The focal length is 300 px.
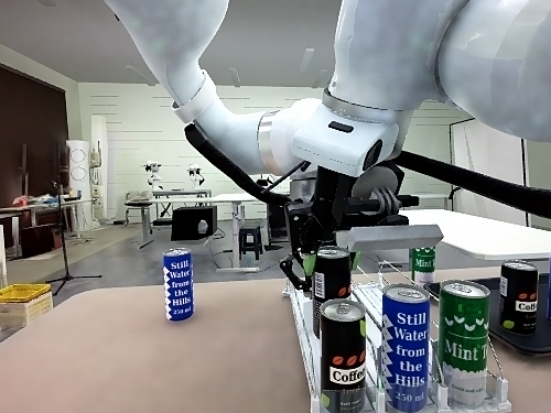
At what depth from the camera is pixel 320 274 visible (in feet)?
1.236

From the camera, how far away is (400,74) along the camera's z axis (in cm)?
22.5

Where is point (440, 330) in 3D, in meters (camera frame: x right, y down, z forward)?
(0.203, 0.152, 0.350)

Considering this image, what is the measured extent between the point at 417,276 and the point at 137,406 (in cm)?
60.4

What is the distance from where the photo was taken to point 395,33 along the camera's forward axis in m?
0.207

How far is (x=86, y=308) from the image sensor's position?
2.225 feet

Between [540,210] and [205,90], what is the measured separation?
38.7cm

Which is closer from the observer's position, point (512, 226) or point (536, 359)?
point (536, 359)

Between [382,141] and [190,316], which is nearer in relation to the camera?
[382,141]

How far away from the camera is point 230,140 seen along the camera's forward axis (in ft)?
1.444

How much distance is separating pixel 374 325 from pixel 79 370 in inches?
18.48

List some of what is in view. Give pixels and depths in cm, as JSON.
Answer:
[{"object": "black soda can", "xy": [345, 328], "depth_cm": 31.4}]

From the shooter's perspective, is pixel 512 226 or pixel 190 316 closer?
pixel 190 316

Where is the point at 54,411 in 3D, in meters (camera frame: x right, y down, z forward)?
(-0.267, 0.250, 0.389)

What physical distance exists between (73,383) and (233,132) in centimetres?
41.5

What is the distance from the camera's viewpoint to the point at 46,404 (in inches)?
15.77

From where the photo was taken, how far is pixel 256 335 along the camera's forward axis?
53.3 cm

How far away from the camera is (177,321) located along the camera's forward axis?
0.596 meters
